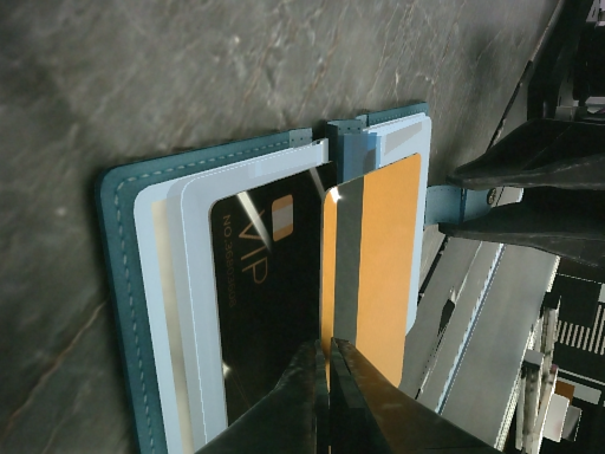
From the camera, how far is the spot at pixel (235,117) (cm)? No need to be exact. 12 cm.
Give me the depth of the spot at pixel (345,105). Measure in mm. 162 mm.
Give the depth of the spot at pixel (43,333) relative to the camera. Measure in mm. 88 mm.
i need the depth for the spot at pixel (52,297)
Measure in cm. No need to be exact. 9 cm.
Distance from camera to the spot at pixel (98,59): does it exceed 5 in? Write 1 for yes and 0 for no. 0
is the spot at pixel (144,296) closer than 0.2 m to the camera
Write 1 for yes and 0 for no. 1
